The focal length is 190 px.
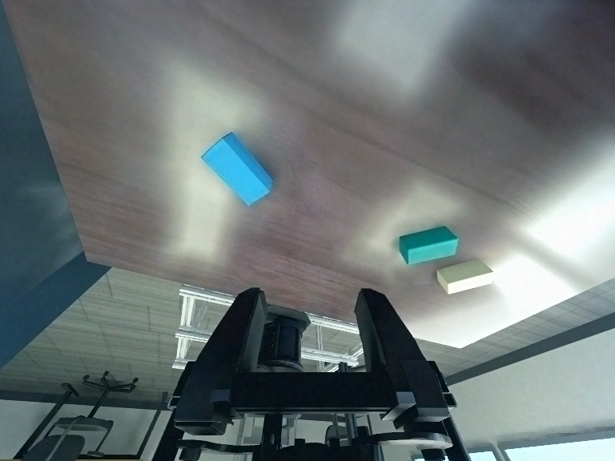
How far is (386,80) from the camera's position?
157 millimetres

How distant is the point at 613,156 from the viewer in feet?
0.65

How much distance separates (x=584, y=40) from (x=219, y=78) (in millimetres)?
288

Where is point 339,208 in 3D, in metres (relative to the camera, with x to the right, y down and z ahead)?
(0.040, -0.027, 0.229)

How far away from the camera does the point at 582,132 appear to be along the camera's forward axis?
0.601 ft

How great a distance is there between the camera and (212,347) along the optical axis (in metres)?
0.07

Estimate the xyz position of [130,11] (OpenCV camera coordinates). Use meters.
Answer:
(-0.125, -0.154, 0.131)

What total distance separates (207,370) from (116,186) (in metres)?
0.25

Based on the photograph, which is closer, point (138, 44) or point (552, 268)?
point (138, 44)

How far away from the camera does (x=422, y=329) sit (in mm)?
418

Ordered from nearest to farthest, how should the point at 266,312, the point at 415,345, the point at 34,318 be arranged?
the point at 415,345
the point at 266,312
the point at 34,318

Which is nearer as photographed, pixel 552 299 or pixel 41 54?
pixel 41 54

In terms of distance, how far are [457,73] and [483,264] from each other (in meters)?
0.26

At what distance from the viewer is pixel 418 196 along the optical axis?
0.22 metres

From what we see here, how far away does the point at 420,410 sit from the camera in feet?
0.19

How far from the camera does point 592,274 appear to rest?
313 millimetres

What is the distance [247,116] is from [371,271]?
0.27 m

